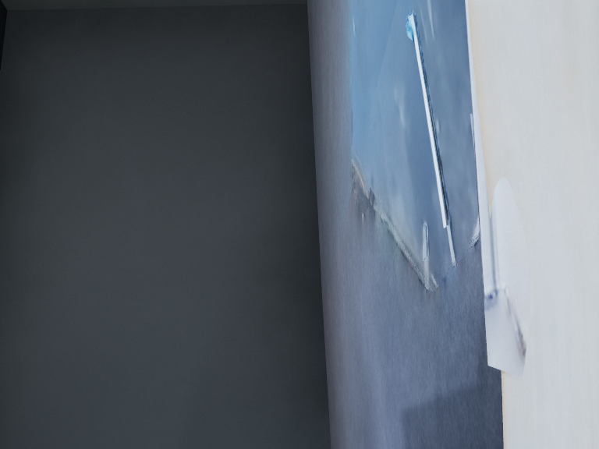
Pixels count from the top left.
The real-world distance between the surface at (492,168) and the surface at (518,350) is approximately 5 inches.
Between the surface at (570,336) and the surface at (518,350), the greater distance from the camera belongs to the surface at (518,350).
The surface at (553,381) has a depth from the camera of 16 inches.
The distance of the surface at (570,336) from the surface at (579,54) is about 6 inches.
The distance separating the surface at (553,381) and the surface at (503,141) is roughly 7 inches.
Given the surface at (492,168) and the surface at (597,411), the farther one from the lens is the surface at (492,168).
The distance between the camera and the surface at (503,141) comes out to 19 inches.
The z-distance from the camera to the surface at (579,54) is 14 inches.
